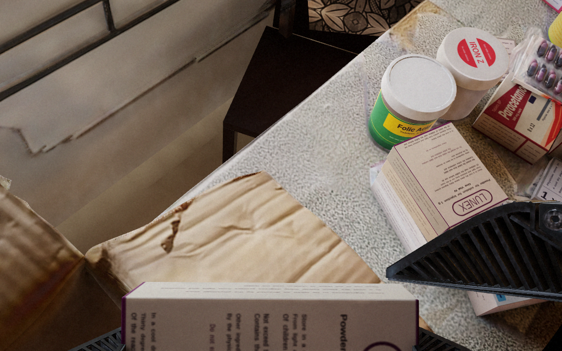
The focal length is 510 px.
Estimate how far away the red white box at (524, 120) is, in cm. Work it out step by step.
Actual size ≈ 9.1 cm
Endpoints: (490, 98), (553, 140)
Apparent size = √((553 - 490)² + (140 - 98)²) = 76 px
Depth = focal length · actual size / apparent size = 510 · 9.1 / 76 = 61.1 cm
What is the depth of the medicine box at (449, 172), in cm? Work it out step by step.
Actual size ≈ 7.9 cm
Endpoints: (413, 198), (476, 155)
Apparent size = √((476 - 413)² + (198 - 155)²) = 76 px
Depth = focal length · actual size / apparent size = 510 · 7.9 / 76 = 53.0 cm
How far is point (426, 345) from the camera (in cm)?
16.7
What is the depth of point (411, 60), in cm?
57.6
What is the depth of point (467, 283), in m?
0.140
